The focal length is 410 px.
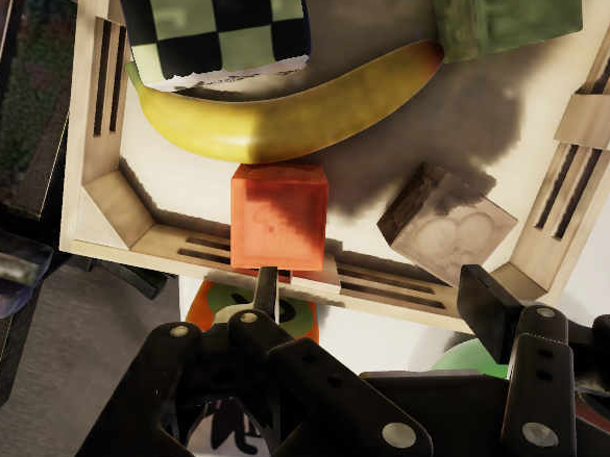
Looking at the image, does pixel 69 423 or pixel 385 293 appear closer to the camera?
pixel 385 293

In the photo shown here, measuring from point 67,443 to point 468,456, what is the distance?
2046 millimetres

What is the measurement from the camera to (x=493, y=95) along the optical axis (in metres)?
0.26

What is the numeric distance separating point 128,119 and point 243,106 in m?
0.08

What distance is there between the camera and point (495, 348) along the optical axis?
0.451 feet

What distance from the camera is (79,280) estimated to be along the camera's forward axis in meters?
1.45

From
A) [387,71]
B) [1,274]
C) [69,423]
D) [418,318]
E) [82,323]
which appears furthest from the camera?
[69,423]

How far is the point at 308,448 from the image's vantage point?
0.08 metres

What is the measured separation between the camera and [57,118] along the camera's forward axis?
0.30 meters

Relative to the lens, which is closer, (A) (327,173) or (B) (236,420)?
(B) (236,420)

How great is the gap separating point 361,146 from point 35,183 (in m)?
0.25

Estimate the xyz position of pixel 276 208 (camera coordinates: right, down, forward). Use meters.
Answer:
(-0.016, -0.011, 0.229)

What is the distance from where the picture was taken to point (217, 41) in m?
0.17

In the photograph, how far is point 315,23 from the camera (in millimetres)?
246

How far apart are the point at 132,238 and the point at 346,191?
5.47 inches

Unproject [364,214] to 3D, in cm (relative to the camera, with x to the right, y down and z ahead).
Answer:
(4.2, -1.0, 28.6)

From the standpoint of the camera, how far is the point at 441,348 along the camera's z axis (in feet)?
1.07
